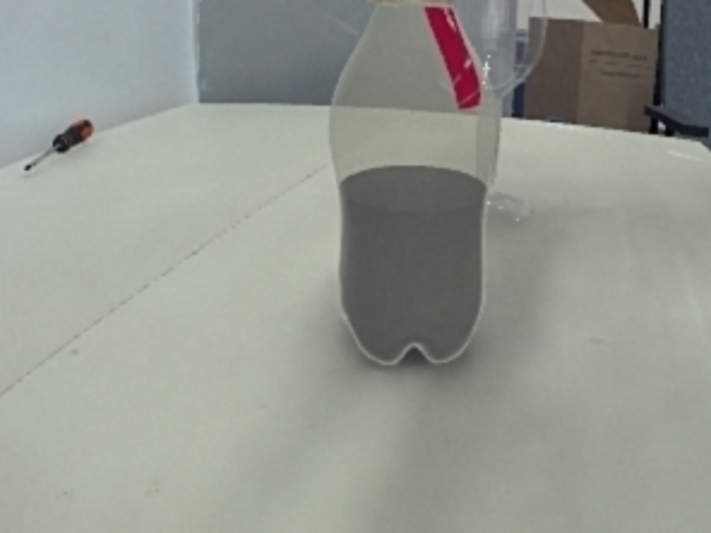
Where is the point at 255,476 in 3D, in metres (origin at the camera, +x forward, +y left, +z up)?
(0.159, 0.032, -0.066)

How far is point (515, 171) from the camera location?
0.451 metres

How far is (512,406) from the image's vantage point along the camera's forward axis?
185 mm

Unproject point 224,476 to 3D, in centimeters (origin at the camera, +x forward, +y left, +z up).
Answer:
(15.9, 4.2, -6.7)

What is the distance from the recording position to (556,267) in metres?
0.284

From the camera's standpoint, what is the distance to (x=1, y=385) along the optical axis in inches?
7.56

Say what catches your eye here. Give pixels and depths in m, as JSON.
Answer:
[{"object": "bottle", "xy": [395, 162], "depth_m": 0.164}]

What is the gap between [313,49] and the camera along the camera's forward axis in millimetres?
813

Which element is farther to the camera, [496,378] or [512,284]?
[512,284]

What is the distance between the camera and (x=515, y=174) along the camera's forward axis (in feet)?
1.459

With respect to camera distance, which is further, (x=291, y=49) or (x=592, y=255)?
(x=291, y=49)

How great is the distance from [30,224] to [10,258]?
2.55 inches

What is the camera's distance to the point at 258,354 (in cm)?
21.9

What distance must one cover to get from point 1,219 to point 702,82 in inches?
64.61

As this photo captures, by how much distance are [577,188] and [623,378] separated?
25.3cm

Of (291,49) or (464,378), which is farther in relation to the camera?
(291,49)

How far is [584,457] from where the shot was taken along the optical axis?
0.522 ft

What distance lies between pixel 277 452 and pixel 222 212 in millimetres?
235
